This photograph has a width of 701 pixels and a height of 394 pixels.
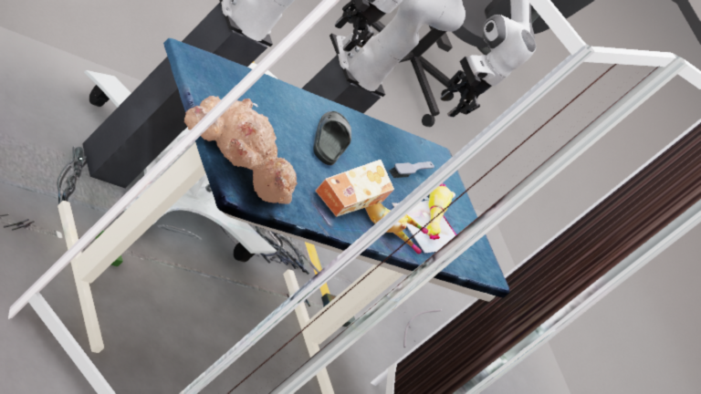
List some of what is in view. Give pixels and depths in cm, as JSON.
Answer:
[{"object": "light grey brush", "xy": [396, 170], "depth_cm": 483.9}, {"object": "brown teddy bear", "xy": [231, 131], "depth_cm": 416.4}, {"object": "snack box", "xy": [366, 186], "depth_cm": 449.1}, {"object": "sandal", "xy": [332, 130], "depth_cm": 471.3}]

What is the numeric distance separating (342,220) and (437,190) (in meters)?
0.515

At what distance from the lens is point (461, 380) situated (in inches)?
195.06

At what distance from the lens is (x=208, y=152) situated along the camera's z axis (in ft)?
13.730

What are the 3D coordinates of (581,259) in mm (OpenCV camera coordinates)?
(699, 189, 4810)

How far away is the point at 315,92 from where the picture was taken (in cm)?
514.9

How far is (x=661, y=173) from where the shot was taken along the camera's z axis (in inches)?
186.65

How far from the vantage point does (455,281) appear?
4.739m

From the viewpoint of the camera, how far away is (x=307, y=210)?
435.7 cm

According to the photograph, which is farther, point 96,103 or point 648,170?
point 96,103

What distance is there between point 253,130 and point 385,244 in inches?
23.96

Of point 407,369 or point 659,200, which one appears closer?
point 659,200

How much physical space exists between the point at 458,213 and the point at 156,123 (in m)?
0.982

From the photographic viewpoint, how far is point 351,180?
14.668 feet

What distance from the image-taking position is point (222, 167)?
418.6cm

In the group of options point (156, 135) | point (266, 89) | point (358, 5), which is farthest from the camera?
point (156, 135)

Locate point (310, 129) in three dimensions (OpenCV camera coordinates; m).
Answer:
(-0.116, -0.199, 4.663)

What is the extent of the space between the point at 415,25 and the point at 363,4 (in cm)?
64.0
